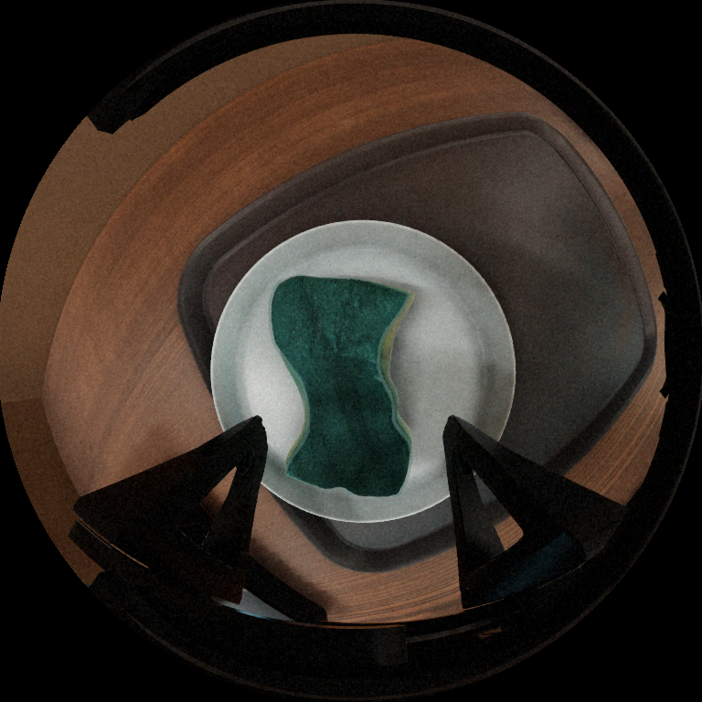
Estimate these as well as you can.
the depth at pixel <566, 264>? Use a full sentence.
From the look of it, pixel <566, 264> is 13.6cm from the camera.
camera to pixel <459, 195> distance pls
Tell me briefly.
Pixel <459, 195> has a depth from the camera of 14.2cm.
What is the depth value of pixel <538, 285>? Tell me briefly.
Pixel <538, 285> sits 14.0cm from the camera.
